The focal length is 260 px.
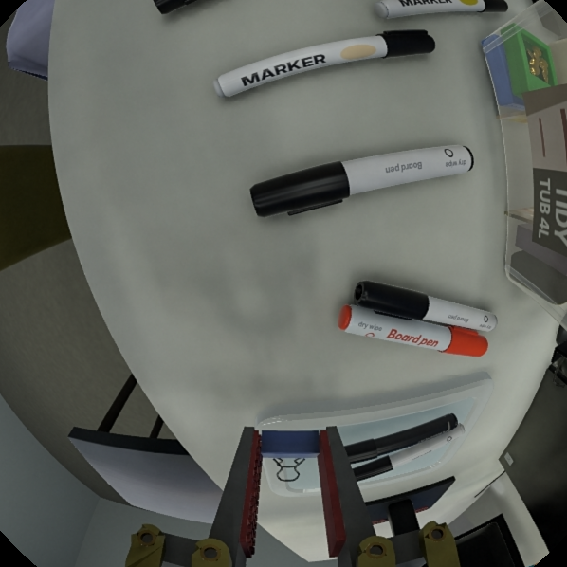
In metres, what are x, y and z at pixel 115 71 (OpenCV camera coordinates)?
(-0.109, -0.136, 0.104)

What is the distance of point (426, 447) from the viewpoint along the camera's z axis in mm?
204

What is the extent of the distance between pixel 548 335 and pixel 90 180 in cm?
46.5

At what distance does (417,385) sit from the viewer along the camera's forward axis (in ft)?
0.662

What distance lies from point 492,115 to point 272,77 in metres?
0.153

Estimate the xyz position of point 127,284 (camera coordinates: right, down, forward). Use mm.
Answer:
(-109, 1, 162)

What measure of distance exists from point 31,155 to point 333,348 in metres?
0.397

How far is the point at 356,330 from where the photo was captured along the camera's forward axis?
0.509 ft

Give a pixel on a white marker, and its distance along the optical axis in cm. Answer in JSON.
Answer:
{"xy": [406, 9], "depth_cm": 8.1}

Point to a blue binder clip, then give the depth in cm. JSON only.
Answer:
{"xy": [297, 448], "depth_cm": 10.5}

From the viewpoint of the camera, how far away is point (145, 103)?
0.117 meters

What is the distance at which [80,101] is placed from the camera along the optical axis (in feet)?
0.359

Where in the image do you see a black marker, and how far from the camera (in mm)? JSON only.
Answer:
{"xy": [430, 426], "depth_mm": 191}

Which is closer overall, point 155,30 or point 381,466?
point 155,30

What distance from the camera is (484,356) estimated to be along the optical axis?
0.637ft

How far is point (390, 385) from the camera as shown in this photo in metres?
0.200

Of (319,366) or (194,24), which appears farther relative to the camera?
(319,366)

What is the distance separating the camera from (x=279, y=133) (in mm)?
128

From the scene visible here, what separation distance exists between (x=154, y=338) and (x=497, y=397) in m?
0.375
